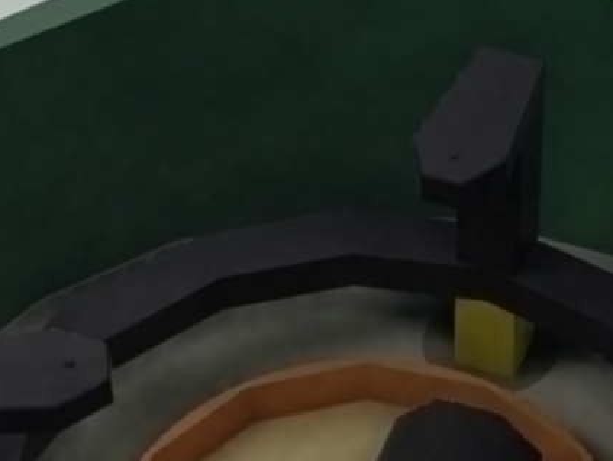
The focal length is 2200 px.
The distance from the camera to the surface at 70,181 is 14.0 inches.
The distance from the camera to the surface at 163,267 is 13.4 inches.
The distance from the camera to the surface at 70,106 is 13.6 inches.
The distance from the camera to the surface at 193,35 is 13.7 inches.
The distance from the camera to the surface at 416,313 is 14.2 inches.
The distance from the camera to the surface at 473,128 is 12.1 inches.
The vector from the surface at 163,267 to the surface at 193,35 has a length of 1.5 inches.
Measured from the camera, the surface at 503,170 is 11.9 inches away.
